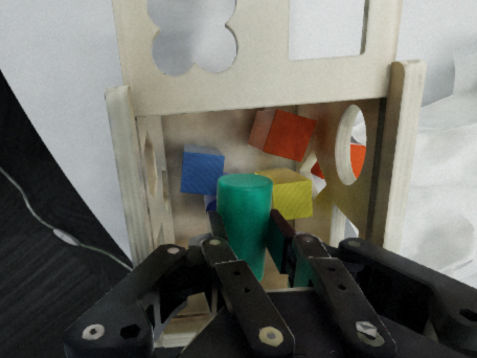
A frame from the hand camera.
Is the pointing axis of your fingers within 20 millimetres of the blue block seen at [198, 165]? Return a boolean.
False
How far does the TCP still need to travel forward to reach the level of the blue block seen at [198, 165]?
40 millimetres
